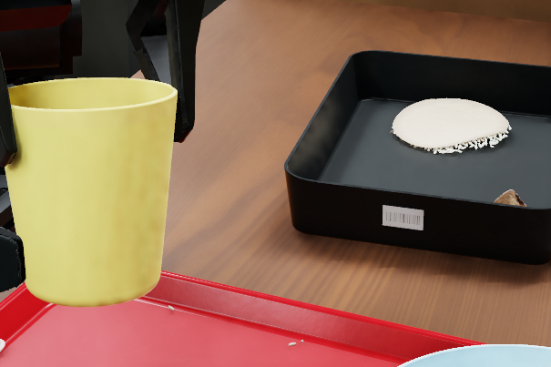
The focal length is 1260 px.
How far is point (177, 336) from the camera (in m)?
0.71
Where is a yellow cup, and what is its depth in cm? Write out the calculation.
Position in the image: (85, 170)
Edges: (8, 188), (168, 195)
Span in the image = sqrt((168 - 8)^2 + (195 - 188)^2) = 160 px
True span: about 6.5 cm
Distance = focal length * true span / span in the image = 1260 * 6.5 / 160 = 51.2 cm
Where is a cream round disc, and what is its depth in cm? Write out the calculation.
Position in the image: (469, 126)
Edges: (392, 126), (510, 126)
Span in the image = 510 - 392 = 118 px
True span: about 9.0 cm
Distance = focal length * true span / span in the image = 1260 * 9.0 / 118 = 96.1 cm
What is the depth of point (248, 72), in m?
1.13
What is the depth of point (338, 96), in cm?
98.4
